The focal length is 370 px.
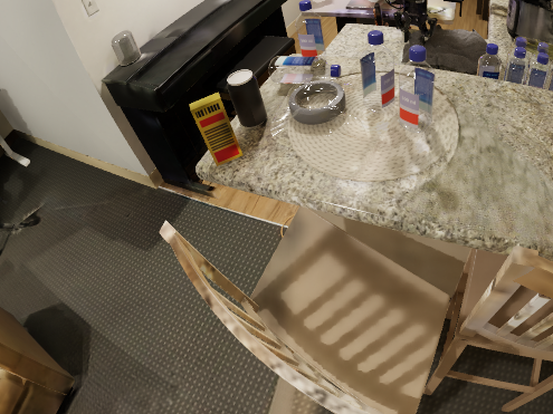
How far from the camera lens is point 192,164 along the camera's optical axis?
229.4 centimetres

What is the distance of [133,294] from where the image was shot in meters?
1.795

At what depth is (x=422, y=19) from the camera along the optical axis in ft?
3.029

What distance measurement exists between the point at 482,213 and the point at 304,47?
1.989 ft

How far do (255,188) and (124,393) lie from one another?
1.369 meters

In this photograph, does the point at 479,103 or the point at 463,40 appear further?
the point at 463,40

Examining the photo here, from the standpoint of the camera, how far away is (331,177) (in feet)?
2.180

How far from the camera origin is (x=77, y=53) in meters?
1.489

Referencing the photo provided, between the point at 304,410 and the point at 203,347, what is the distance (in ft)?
1.709

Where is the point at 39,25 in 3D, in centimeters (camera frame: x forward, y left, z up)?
(145.9, 126.9, 88.3)

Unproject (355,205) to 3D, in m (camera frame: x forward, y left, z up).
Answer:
(0.614, -0.135, 0.001)

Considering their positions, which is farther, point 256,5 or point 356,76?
point 256,5

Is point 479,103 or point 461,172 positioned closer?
point 461,172

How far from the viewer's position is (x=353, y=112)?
75.9 centimetres

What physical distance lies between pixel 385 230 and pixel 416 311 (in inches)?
19.03

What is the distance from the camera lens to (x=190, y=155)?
2.245 m

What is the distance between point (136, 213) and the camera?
7.043ft
